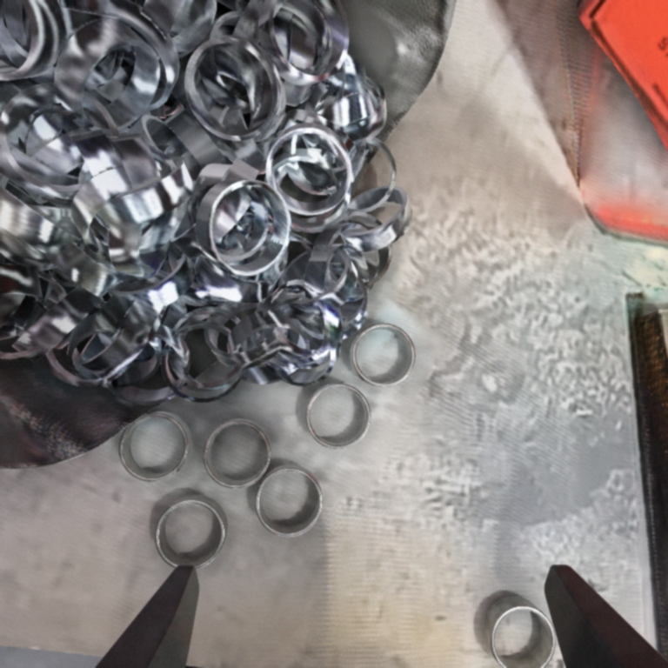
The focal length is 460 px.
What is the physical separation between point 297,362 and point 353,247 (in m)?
0.073

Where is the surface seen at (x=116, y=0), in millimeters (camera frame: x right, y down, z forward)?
(-92, -141, 195)

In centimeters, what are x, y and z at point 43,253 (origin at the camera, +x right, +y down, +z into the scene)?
(-12.8, -3.5, 20.3)

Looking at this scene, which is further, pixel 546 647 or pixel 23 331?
pixel 546 647

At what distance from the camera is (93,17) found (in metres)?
0.183

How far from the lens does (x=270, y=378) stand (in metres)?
0.269

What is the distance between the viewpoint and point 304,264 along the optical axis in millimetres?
278

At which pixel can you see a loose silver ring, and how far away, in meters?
[390,328], 0.277 meters

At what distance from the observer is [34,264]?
205 mm

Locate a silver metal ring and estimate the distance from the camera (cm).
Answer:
(264, 518), 26.1 cm

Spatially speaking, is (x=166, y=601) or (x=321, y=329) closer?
(x=166, y=601)

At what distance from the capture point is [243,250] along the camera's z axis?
0.249 m

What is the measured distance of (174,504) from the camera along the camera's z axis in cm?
25.6

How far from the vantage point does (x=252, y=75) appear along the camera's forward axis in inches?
8.93

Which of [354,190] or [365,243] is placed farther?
[354,190]

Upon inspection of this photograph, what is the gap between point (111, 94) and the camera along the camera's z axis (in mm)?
224

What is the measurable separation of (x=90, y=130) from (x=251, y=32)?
9.4 centimetres

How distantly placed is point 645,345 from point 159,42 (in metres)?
0.318

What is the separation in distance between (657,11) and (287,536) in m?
0.368
